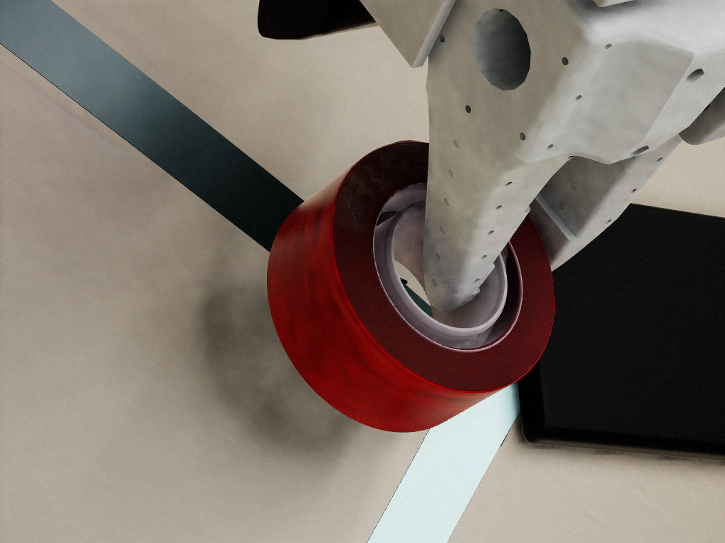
Between the surface at (72, 312) and the surface at (723, 236), the one lying at greater depth is the surface at (723, 236).
The distance separating the surface at (324, 256) and the surface at (353, 213) is roughly 11 mm.
Relative to the camera, the surface at (423, 242) sits at a depth of 476 mm.
The additional distance from the camera to the surface at (595, 493), beyond the surface at (324, 256), is 78 mm.
In camera coordinates, the surface at (353, 213) has a depth of 450 mm.
Along the camera's viewing axis, the surface at (4, 437) is 455 mm out.
Taking depth into account, the surface at (723, 236) and the surface at (423, 242) are 112 mm apart.
